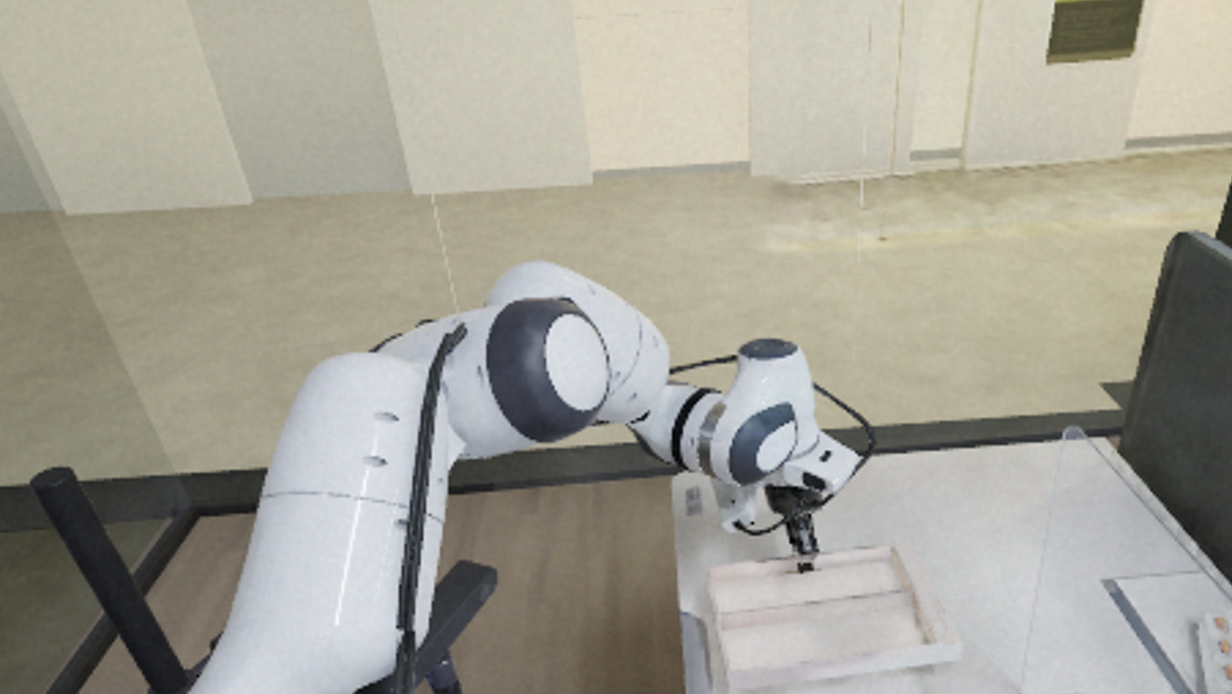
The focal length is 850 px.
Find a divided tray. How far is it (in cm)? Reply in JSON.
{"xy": [809, 640], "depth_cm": 108.5}
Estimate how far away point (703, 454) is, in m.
0.952
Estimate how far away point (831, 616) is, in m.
1.117
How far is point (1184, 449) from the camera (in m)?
1.268
